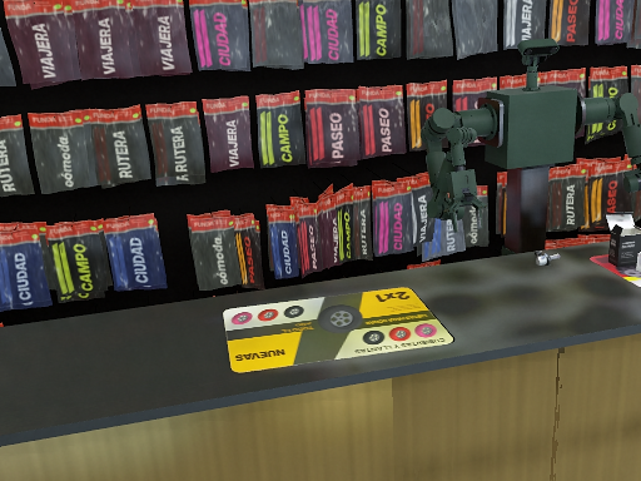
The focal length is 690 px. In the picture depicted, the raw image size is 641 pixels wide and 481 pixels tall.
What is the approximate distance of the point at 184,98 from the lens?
10.628 ft

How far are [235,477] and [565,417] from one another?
945mm

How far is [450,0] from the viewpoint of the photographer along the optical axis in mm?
3398

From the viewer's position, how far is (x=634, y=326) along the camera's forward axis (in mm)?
1862

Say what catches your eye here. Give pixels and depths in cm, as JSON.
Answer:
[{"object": "small black carton", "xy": [625, 236], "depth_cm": 221.9}]

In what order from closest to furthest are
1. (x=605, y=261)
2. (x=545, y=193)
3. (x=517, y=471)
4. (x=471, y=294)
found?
(x=517, y=471), (x=471, y=294), (x=605, y=261), (x=545, y=193)

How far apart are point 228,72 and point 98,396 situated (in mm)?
1981

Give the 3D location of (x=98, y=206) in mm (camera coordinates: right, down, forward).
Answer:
(-1069, -166, 3295)

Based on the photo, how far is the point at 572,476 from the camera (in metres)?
2.036

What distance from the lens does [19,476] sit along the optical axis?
161.9 cm

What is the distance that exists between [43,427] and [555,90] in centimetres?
213.7

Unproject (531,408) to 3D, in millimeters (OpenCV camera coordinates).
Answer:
(592, 472, 1922)

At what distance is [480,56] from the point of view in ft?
11.559

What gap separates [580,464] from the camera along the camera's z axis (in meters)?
2.028

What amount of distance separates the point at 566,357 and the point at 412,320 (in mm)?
433

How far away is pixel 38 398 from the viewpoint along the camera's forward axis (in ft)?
5.460

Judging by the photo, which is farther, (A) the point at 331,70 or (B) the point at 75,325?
(A) the point at 331,70
